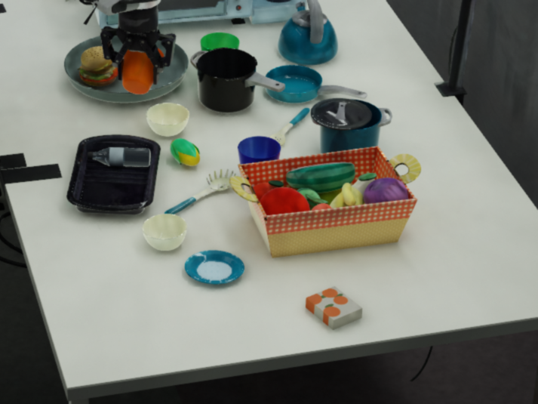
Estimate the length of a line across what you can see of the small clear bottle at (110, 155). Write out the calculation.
Actual span ≈ 11.7 cm
Edges: (87, 155), (150, 157)
Span in the image = sqrt((150 - 87)^2 + (157 - 155)^2) = 63 px
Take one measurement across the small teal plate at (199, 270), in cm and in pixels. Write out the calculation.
Actual span ≈ 10.1 cm
Edges: (184, 266), (244, 266)
Span in the image = 244 - 184 = 60 px
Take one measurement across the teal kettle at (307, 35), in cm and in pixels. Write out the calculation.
Actual span ≈ 12.0 cm
Edges: (279, 53), (331, 22)
Span in the image = sqrt((331 - 279)^2 + (53 - 22)^2) = 61 px
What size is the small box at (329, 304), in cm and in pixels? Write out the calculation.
Actual span ≈ 7.9 cm
Edges: (316, 293), (351, 322)
Span in the image = sqrt((351 - 316)^2 + (322 - 293)^2) = 45 px
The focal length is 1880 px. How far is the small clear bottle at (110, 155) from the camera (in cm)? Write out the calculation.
Distance = focal length * actual span / span in the image = 1880 * 11.7 / 63 = 349.1 cm
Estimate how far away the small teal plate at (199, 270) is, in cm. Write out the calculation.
Distance = focal length * actual span / span in the image = 1880 * 10.1 / 60 = 316.5 cm
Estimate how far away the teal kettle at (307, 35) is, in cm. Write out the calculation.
Distance = focal length * actual span / span in the image = 1880 * 12.0 / 61 = 369.8 cm
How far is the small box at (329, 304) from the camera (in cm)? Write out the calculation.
Distance = focal length * actual span / span in the image = 1880 * 7.9 / 45 = 330.0 cm
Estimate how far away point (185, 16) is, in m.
3.90
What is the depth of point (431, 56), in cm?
489.2
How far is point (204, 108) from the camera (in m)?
3.67
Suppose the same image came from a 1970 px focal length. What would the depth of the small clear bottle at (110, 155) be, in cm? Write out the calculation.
Distance = focal length * actual span / span in the image = 1970 * 11.7 / 63 = 365.9 cm
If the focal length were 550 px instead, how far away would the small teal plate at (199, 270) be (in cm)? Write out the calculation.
Distance = focal length * actual span / span in the image = 550 * 10.1 / 60 = 92.6 cm
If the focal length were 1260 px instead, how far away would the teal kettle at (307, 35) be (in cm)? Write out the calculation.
Distance = focal length * actual span / span in the image = 1260 * 12.0 / 61 = 247.9 cm
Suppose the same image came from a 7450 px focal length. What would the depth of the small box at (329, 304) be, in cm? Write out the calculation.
Distance = focal length * actual span / span in the image = 7450 * 7.9 / 45 = 1307.9 cm
